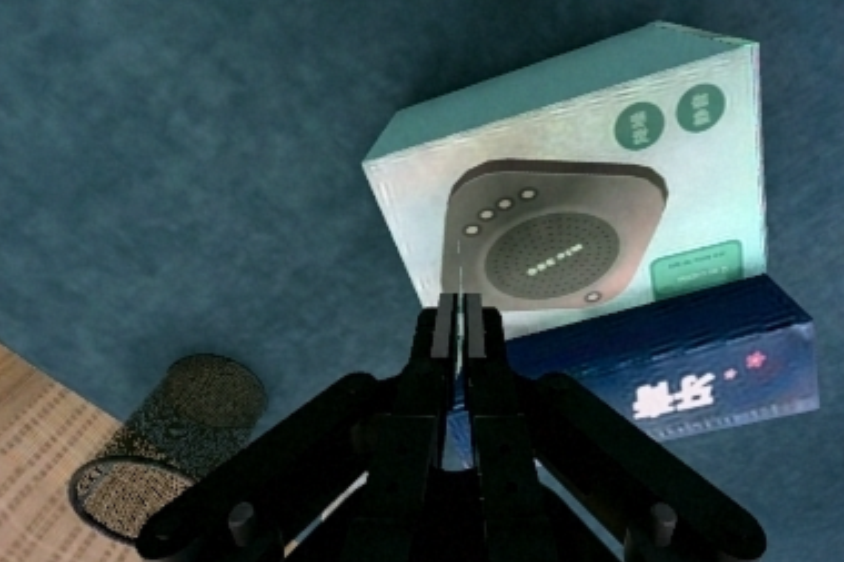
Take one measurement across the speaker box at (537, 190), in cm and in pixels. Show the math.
True size ≈ 15.9 cm
Endpoints: (389, 228), (761, 135)
Apparent size = √((761 - 389)² + (228 - 135)²) = 383 px
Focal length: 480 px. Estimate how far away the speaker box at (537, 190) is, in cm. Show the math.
Depth = focal length · true size / apparent size = 480 · 15.9 / 383 = 19.9 cm
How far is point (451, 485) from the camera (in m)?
0.104
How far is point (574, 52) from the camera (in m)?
0.267
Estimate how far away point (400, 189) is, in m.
0.203
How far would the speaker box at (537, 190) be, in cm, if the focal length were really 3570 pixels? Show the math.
Depth = focal length · true size / apparent size = 3570 · 15.9 / 383 = 148.2 cm
